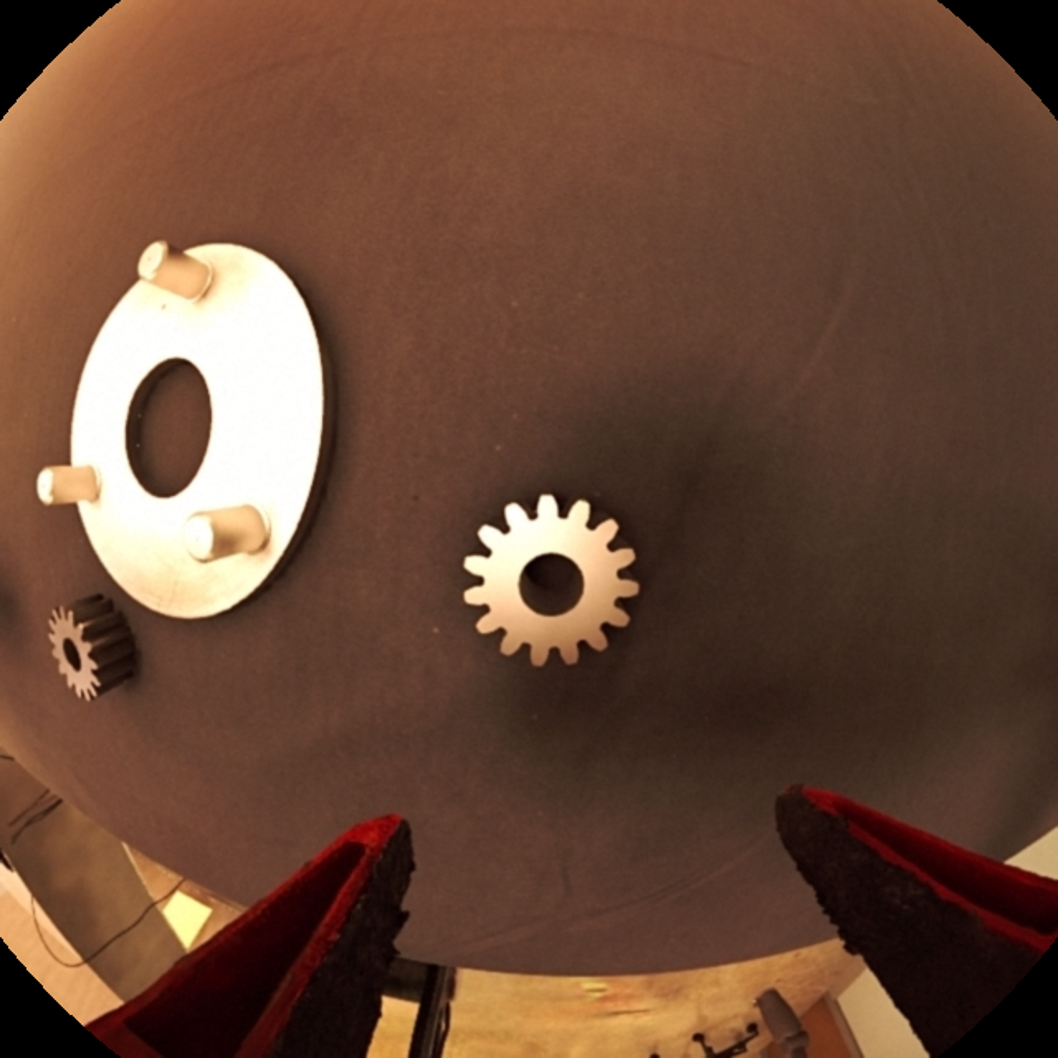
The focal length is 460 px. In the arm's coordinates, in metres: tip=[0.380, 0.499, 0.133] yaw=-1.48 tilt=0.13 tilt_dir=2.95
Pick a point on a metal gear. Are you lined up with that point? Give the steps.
Metal gear: at (584, 615)
Spot straight below the gripper: (577, 680)
Offset right in the picture ≈ -0.001 m
Offset up in the picture ≈ 0.029 m
Picture right, in the arm's axes = (cos(yaw), sin(yaw)) = (cos(-1.48), sin(-1.48)) = (0.091, -0.996)
Picture up, in the arm's axes = (-sin(yaw), cos(yaw)) = (0.996, 0.091)
Move = offset right × picture right + offset up × picture up = -0.001 × (0.091, -0.996) + 0.029 × (0.996, 0.091) = (0.029, 0.004) m
New position = tip + move = (0.380, 0.499) + (0.029, 0.004) = (0.409, 0.503) m
Distance to move = √(0.029² + 0.004²) = 0.029 m
Lined up (within 0.02 m)? 0.029 ≥ 0.02, so no
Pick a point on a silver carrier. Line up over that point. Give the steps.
Silver carrier: at (285, 402)
Spot straight below the gripper: (577, 680)
Offset right in the picture ≈ -0.089 m
Offset up in the picture ≈ 0.086 m
Picture right, in the arm's axes = (cos(yaw), sin(yaw)) = (cos(-1.48), sin(-1.48)) = (0.091, -0.996)
Picture up, in the arm's axes = (-sin(yaw), cos(yaw)) = (0.996, 0.091)
Move = offset right × picture right + offset up × picture up = -0.089 × (0.091, -0.996) + 0.086 × (0.996, 0.091) = (0.078, 0.096) m
New position = tip + move = (0.380, 0.499) + (0.078, 0.096) = (0.458, 0.595) m
Distance to move = √(0.078² + 0.096²) = 0.124 m
Lined up before the move (within 0.02 m)? 0.124 ≥ 0.02, so no
